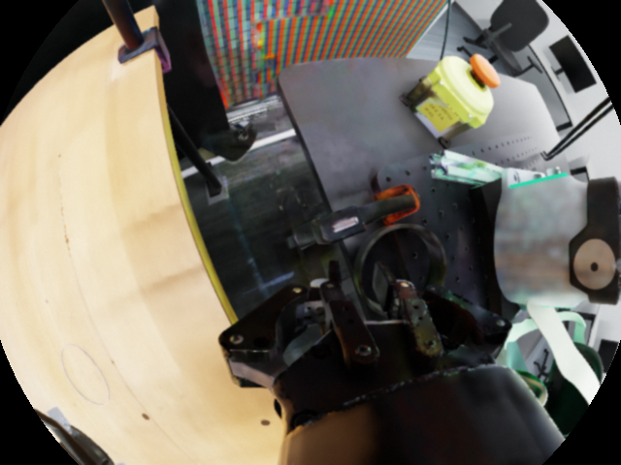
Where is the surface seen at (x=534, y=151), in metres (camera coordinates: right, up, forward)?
(0.456, 0.165, 0.278)

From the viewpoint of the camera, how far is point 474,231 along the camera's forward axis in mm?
217

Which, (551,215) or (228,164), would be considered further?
(228,164)

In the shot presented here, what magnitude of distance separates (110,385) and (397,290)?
286 millimetres

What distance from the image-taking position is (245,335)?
7.9 centimetres

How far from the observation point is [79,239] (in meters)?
0.135

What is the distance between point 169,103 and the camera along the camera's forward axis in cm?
54.3

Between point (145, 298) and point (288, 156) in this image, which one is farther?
point (288, 156)

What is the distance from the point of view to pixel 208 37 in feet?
1.477

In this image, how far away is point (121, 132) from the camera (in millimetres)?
148

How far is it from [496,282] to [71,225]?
44.5 cm

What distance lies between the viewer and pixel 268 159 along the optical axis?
3.399 feet

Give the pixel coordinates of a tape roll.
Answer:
(436,263)

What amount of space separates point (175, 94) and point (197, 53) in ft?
0.511

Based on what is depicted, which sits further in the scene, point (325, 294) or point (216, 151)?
point (216, 151)

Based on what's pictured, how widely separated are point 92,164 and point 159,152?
84 mm

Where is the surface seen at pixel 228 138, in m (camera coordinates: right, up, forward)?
(-0.368, 0.425, 0.911)

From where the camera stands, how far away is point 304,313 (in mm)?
118
